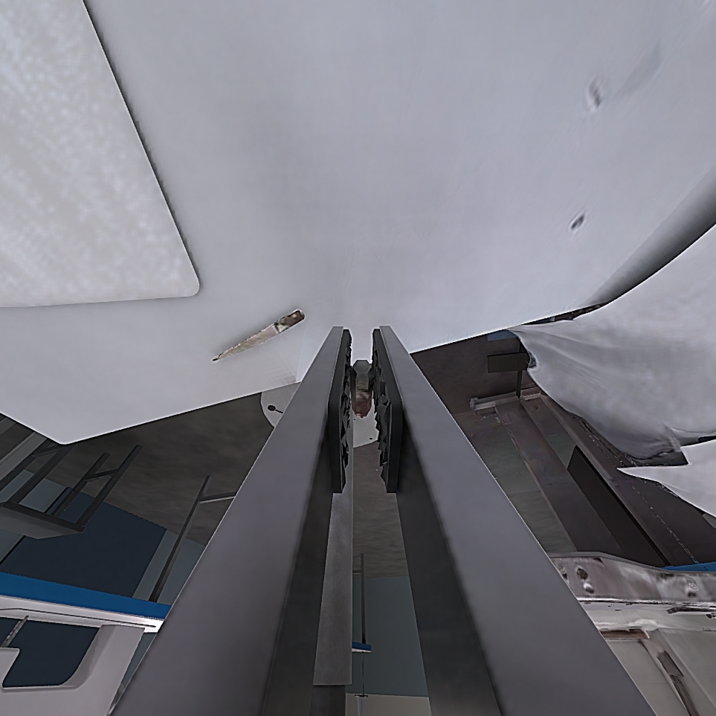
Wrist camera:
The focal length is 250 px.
which is nearer, the spot at column 694, row 668 or the spot at column 240, row 407
The spot at column 694, row 668 sits closer.
What distance is there between the spot at column 240, row 407 and the spot at column 36, row 213?
Estimated: 132.8 centimeters.
depth of the spot at column 22, row 156
9.6 centimeters, roughly.
